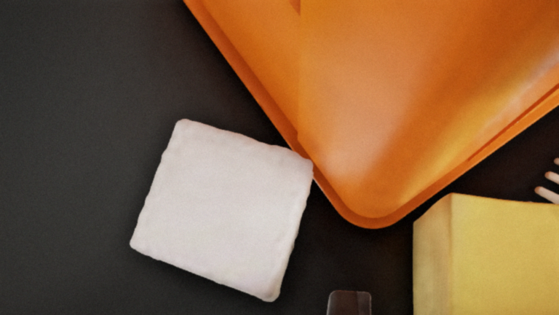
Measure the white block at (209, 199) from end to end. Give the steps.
Actual size ≈ 3.4 cm
Endpoints: (154, 178), (298, 233)
Size in pixels = sqrt((298 - 154)^2 + (233 - 178)^2) = 154 px
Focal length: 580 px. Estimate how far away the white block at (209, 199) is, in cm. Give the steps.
Distance = focal length * actual size / size in pixels = 580 * 3.4 / 154 = 12.8 cm
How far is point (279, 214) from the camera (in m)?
0.125
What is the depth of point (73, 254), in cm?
15.0
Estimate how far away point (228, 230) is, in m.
0.124
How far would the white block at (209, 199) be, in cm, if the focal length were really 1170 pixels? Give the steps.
Distance = focal length * actual size / size in pixels = 1170 * 3.4 / 154 = 25.8 cm
